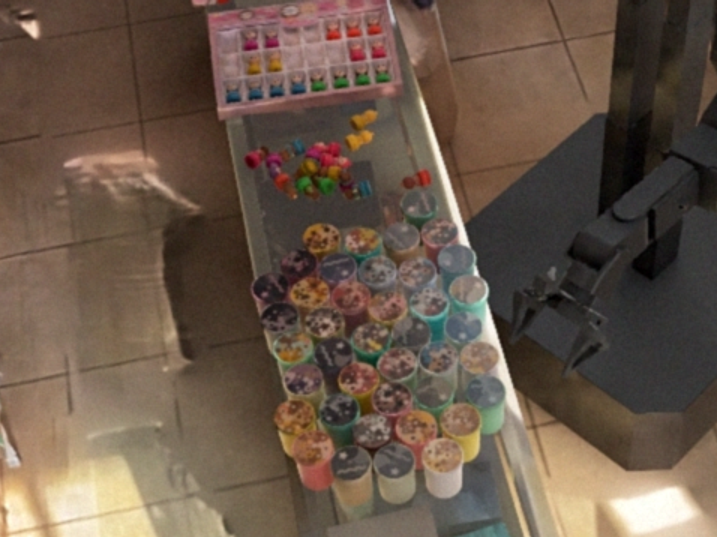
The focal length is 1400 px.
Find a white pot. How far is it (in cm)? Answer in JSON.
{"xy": [444, 491], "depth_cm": 167.6}
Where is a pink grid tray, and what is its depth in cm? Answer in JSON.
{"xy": [299, 18], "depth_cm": 215.5}
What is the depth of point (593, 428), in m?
2.723
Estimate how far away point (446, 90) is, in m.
3.004
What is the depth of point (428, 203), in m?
1.877
